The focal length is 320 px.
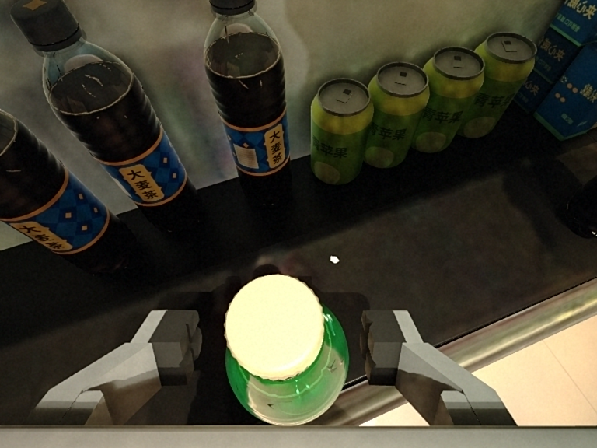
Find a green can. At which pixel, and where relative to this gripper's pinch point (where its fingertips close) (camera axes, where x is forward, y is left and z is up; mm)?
(340,119), offset (200, -48, 139)

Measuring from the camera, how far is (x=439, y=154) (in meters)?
0.43

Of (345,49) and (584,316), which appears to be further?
(584,316)

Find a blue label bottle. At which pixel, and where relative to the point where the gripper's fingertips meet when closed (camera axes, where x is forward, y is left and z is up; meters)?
[130, 120], offset (0.122, 0.119, 0.112)

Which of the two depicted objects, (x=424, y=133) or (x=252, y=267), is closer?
(x=252, y=267)

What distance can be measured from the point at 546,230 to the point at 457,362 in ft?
0.63

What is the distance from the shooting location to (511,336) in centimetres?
32.5

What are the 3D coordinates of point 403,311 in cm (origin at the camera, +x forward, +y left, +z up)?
(10.6, -3.5, -2.9)

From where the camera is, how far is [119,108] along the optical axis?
0.737 feet

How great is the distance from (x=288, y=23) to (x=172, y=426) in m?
0.31

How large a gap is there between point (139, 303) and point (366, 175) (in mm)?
308

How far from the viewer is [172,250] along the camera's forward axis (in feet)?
1.21

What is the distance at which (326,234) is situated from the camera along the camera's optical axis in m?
0.37

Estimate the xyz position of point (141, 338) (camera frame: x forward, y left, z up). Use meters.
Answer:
(0.094, 0.046, -0.034)

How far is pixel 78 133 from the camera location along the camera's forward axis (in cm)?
23.1

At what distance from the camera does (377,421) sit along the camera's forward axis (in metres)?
0.81

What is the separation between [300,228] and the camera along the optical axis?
0.38 metres

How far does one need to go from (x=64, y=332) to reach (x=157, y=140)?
0.746 ft

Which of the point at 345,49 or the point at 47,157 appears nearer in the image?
the point at 47,157
